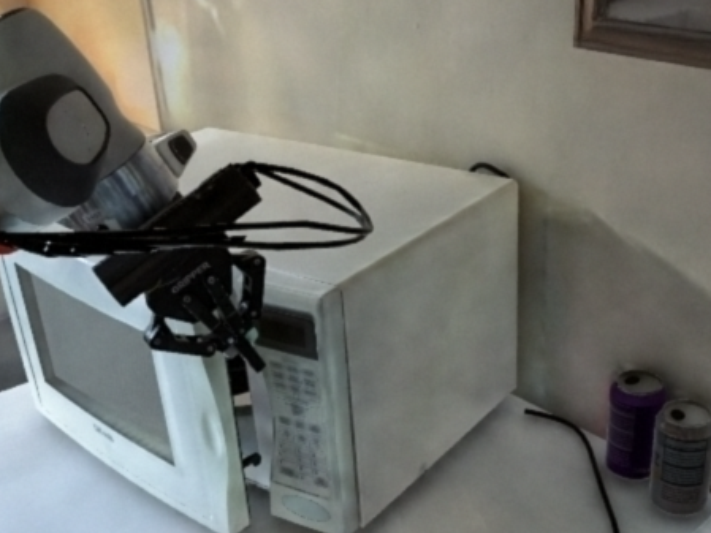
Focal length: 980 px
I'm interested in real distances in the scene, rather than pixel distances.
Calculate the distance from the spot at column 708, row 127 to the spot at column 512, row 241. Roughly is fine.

30 centimeters.

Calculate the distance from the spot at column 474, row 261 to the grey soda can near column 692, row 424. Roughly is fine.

31 centimeters.

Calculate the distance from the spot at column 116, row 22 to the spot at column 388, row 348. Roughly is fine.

115 centimeters.

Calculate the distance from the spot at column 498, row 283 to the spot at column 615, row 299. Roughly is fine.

15 centimeters.

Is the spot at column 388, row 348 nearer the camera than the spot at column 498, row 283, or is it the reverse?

The spot at column 388, row 348.

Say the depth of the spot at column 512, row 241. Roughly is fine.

122 centimeters.

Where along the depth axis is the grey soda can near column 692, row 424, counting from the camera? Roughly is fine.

102 centimeters.

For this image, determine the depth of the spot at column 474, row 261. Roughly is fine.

115 centimeters.

